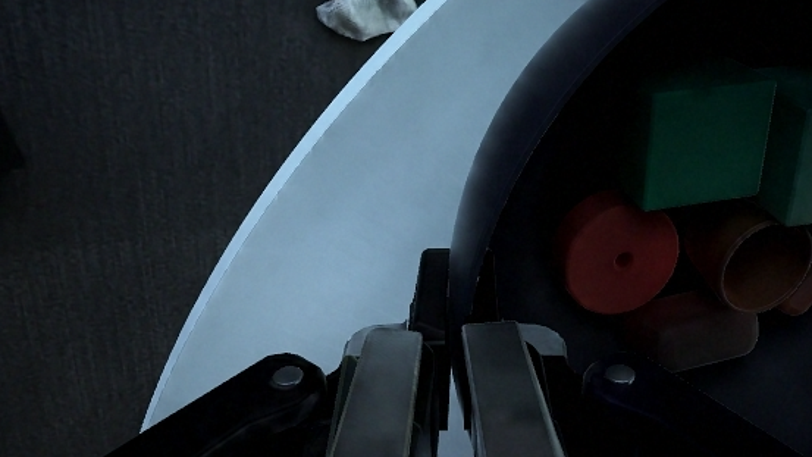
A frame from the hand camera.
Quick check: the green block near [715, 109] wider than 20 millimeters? Yes.
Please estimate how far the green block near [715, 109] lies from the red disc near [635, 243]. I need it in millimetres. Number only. 45
